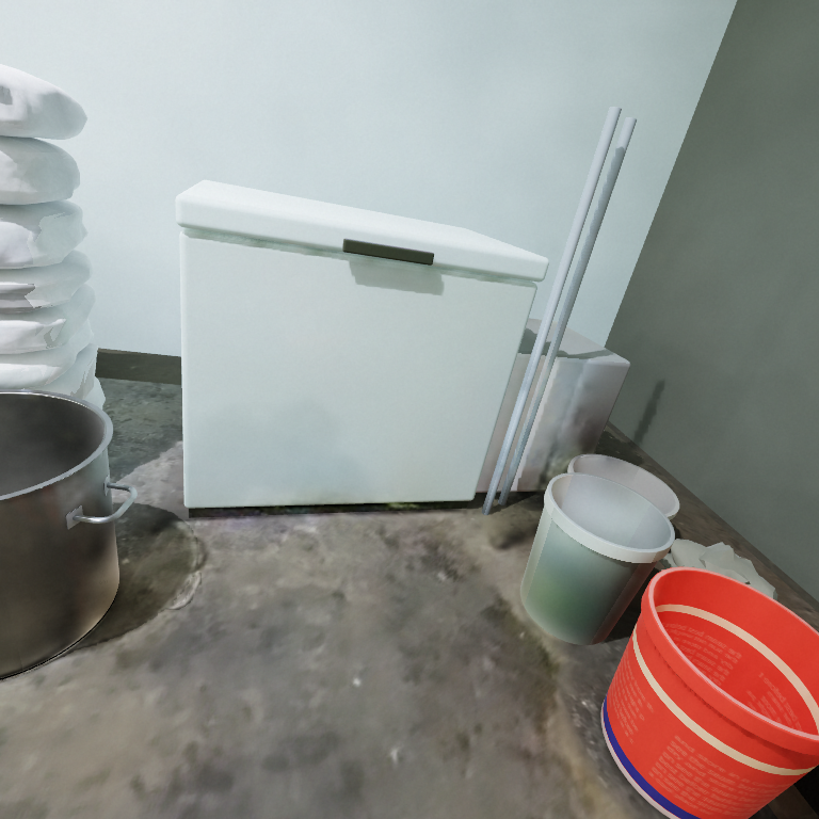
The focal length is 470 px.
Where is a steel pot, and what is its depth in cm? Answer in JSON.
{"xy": [22, 573], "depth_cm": 80.3}
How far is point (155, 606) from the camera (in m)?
1.063
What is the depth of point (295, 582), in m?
1.196
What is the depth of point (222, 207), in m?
0.976
